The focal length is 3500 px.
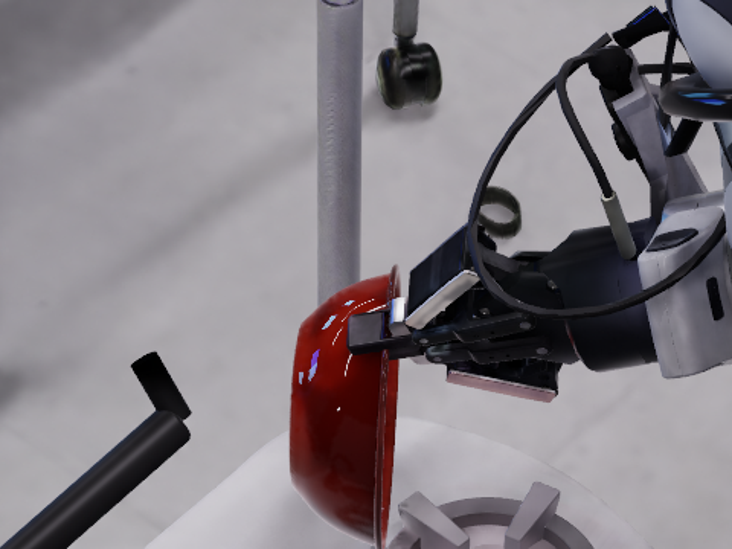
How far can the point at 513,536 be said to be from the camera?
2.022 meters

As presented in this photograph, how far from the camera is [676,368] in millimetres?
1708

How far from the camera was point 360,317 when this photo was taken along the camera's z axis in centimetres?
184.6

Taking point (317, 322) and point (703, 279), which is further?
point (317, 322)

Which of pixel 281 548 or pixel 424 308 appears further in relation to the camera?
pixel 281 548

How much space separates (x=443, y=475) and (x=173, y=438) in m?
0.934

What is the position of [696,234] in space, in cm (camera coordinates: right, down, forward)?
(16.3, -2.0, 172.5)

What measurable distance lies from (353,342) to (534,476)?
11.28 inches

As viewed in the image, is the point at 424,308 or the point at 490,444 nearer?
the point at 424,308

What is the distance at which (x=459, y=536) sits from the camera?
2.022 metres

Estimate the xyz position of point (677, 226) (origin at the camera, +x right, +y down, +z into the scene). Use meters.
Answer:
(0.155, -0.024, 1.744)

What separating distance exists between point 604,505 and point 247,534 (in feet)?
0.697

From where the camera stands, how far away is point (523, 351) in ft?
5.962

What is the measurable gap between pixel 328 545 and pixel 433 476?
0.274ft

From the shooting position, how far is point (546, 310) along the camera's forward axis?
1.711m

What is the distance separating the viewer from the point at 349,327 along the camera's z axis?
1.845 metres

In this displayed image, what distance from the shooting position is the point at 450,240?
5.869ft

